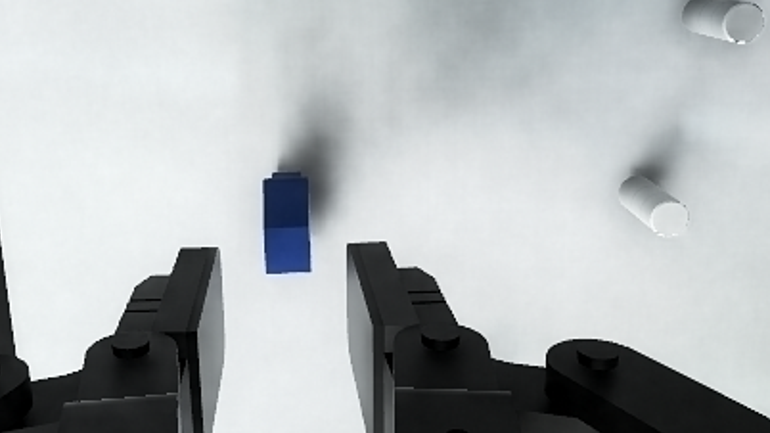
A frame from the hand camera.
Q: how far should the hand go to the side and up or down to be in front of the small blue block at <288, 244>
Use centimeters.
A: You point straight at the small blue block at <288, 244> after moving 0.1 cm right and 0.4 cm up.
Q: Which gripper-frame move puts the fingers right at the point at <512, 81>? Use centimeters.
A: Expressed in the hand's own frame, the displacement to the point at <512, 81> is 4.9 cm right, 3.2 cm up and 4.8 cm forward.
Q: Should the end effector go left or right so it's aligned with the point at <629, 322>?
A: Horizontally, the point at <629, 322> is offset from the gripper to the right.
